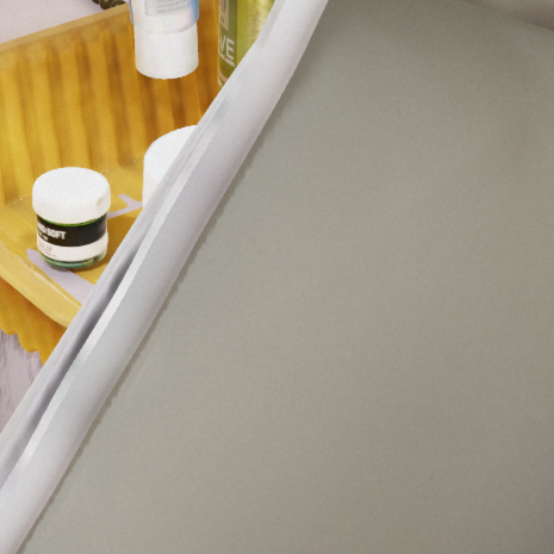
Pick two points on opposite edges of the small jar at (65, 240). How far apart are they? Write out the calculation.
Physical span ≈ 2.9 cm
Edges: (37, 241), (107, 239)
Span in the image = √((107 − 37)² + (241 − 239)²) = 70 px
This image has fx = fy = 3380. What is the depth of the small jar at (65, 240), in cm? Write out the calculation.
Depth = focal length × physical span ÷ span in the image = 3380 × 2.9 ÷ 70 = 140.0 cm
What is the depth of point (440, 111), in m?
1.092
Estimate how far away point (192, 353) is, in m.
1.092
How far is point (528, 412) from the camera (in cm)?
117.9
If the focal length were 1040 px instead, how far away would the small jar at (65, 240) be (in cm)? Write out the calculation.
Depth = focal length × physical span ÷ span in the image = 1040 × 2.9 ÷ 70 = 43.1 cm
